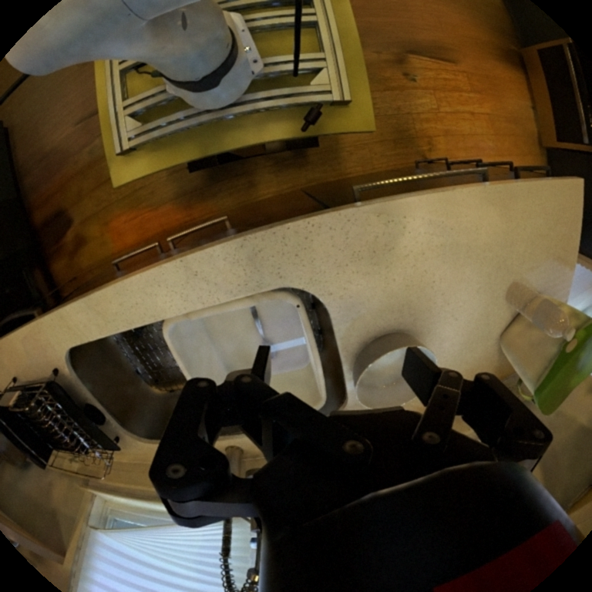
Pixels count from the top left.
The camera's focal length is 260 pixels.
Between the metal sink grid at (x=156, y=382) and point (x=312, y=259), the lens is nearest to point (x=312, y=259).
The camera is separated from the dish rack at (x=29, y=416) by 50.0 centimeters.
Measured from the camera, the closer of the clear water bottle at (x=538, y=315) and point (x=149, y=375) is the clear water bottle at (x=538, y=315).
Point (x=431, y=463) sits 6.0 centimeters from the camera.
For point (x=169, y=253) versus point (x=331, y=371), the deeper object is point (x=331, y=371).
